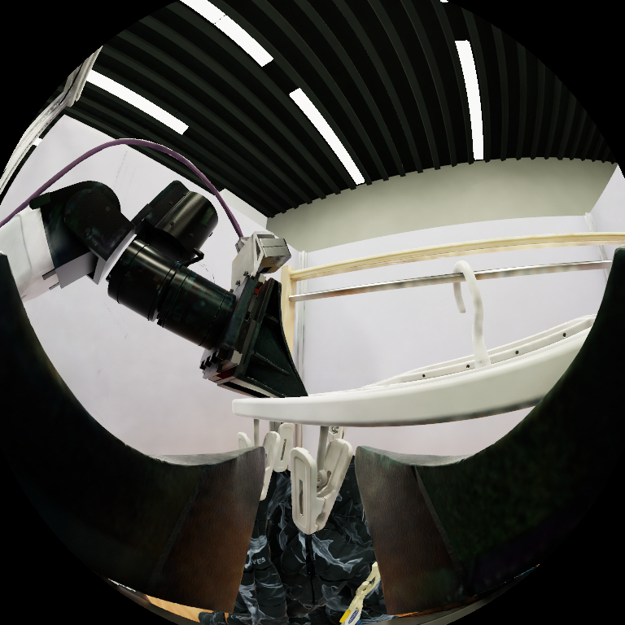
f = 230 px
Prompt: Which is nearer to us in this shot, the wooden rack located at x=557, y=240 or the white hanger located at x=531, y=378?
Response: white hanger

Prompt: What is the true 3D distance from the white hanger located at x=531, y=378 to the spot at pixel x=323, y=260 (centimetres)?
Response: 93.1

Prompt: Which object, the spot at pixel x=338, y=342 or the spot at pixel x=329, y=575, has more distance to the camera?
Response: spot at pixel x=338, y=342

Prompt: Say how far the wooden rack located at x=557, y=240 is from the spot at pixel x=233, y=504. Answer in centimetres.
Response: 33.6

